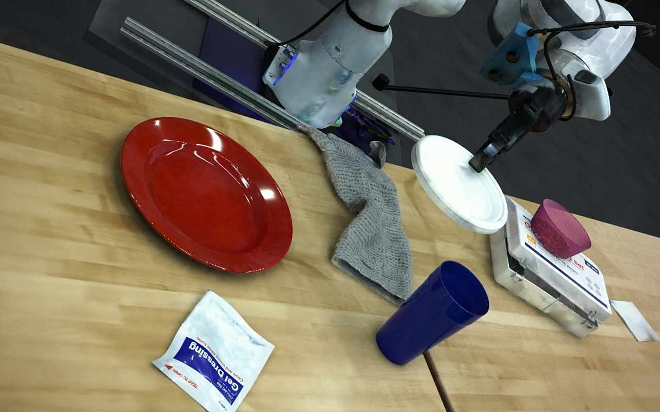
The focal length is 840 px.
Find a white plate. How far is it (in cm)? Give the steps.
Pixel: (473, 200)
Opposite edges: (416, 142), (501, 227)
Size in pixels = sqrt((501 - 416)^2 + (227 - 142)^2) = 120 px
Real size: about 15.4 cm
Distance = focal length * real size / size in pixels = 840 * 15.4 / 120 = 107.8 cm
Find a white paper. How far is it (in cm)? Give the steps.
Pixel: (627, 309)
Opposite edges: (619, 300), (649, 340)
Size in pixels = sqrt((649 - 619)^2 + (340 - 300)^2) = 50 px
Real size: about 9.9 cm
Distance = focal length * real size / size in pixels = 840 * 9.9 / 50 = 166.3 cm
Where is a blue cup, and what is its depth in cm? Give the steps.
Pixel: (414, 329)
Opposite edges: (379, 350), (477, 278)
Size in pixels = sqrt((477 - 379)^2 + (350 - 278)^2) = 122 px
Real size: about 16.6 cm
Distance = focal length * real size / size in pixels = 840 * 16.6 / 122 = 114.3 cm
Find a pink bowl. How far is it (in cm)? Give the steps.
Pixel: (551, 218)
Opposite edges: (537, 209), (580, 252)
Size in pixels = sqrt((580 - 537)^2 + (252 - 209)^2) = 61 px
Real size: about 10.7 cm
Distance = focal length * real size / size in pixels = 840 * 10.7 / 61 = 147.3 cm
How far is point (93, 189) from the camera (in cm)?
101.3
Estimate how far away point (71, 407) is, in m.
0.81
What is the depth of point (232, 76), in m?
1.63
